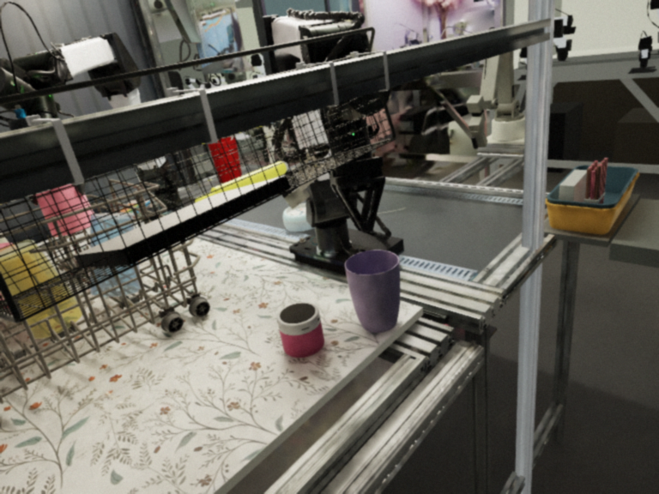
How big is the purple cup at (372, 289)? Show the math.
Real span ≈ 12.1 cm
Edge pixels: (371, 250), (374, 332)
Span in the image = √((374 - 371)² + (332 - 250)²) = 82 px
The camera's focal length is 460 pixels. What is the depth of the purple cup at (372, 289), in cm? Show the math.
Depth = focal length × real span / span in the image = 460 × 12.1 / 82 = 67.9 cm
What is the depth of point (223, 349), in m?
0.694
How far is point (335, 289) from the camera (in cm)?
81.0
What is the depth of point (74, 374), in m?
0.693
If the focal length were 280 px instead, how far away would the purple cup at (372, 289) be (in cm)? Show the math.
Depth = focal length × real span / span in the image = 280 × 12.1 / 82 = 41.3 cm
